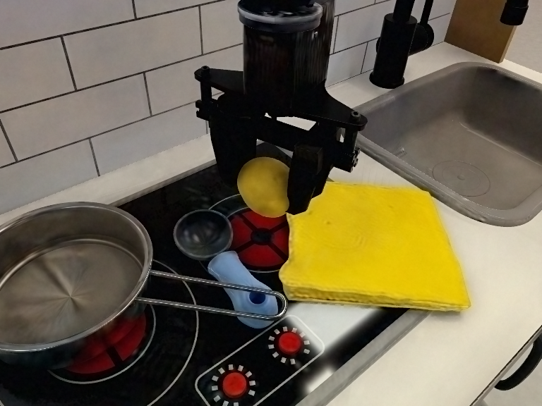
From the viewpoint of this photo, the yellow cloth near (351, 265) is twenty-eight centimetres away.
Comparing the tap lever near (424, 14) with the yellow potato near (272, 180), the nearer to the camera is the yellow potato.
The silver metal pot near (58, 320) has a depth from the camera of twenty-five centimetres.
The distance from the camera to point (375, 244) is twenty-nine centimetres.
